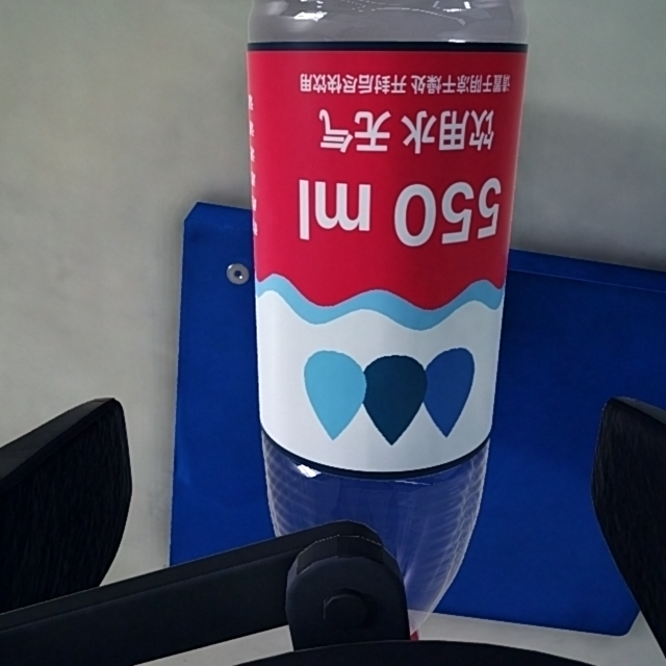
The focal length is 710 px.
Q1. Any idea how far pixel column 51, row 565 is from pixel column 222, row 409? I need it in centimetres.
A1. 13.9 cm

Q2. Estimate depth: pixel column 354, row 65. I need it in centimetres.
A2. 13.3 cm

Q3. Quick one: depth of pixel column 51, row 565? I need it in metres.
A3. 0.101 m

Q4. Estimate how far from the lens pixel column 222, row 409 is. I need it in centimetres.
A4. 24.0 cm

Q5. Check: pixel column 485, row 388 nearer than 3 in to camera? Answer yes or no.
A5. no

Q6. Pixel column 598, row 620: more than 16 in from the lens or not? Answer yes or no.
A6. no

